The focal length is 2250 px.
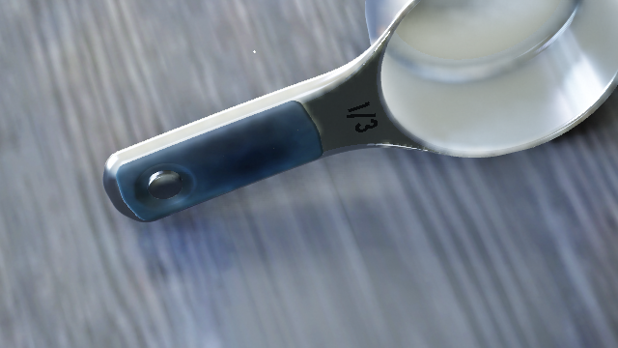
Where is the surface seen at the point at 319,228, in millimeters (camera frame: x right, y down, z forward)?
(2, 13, 549)

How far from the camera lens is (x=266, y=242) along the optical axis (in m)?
0.548

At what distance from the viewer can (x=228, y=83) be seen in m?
0.581

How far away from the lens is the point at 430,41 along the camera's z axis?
1.844 feet

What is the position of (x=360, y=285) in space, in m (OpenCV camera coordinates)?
(0.012, 0.027, 0.537)

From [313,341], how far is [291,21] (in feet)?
0.332

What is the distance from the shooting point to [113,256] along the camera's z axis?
55.0 centimetres

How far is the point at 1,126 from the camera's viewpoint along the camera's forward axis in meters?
0.580

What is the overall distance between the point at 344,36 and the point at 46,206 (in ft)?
0.295

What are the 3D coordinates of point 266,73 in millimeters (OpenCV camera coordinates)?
(-11, -26, 581)

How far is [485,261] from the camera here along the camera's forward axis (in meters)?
0.538

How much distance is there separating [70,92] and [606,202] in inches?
5.63

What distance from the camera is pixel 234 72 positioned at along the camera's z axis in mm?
583

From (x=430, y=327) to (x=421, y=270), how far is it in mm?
17

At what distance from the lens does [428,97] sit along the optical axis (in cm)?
56.2

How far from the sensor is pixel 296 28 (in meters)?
0.590

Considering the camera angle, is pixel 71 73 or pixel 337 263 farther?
pixel 71 73

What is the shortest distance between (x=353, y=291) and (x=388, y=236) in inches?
0.70

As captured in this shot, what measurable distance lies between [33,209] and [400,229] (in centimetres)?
9.3

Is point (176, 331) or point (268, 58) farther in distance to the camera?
point (268, 58)
